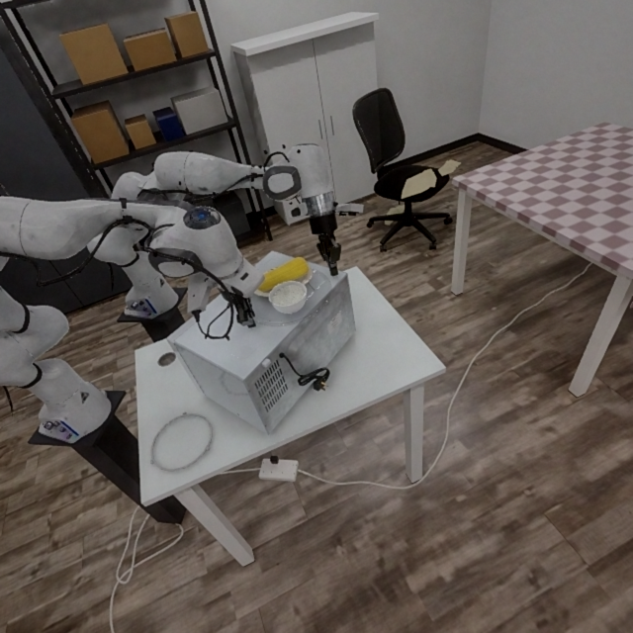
- range to the white bowl at <287, 310>: 3.3 feet
- distant one of the surface at <282, 374>, the surface at <469, 416>: the surface at <469, 416>
- the surface at <591, 176> camera depth: 5.9 feet
- estimated depth of the surface at <535, 323>: 7.2 feet
- estimated depth of the surface at <604, 398>: 5.9 feet
- closest between the surface at <429, 309> and the surface at <59, 481>: the surface at <59, 481>
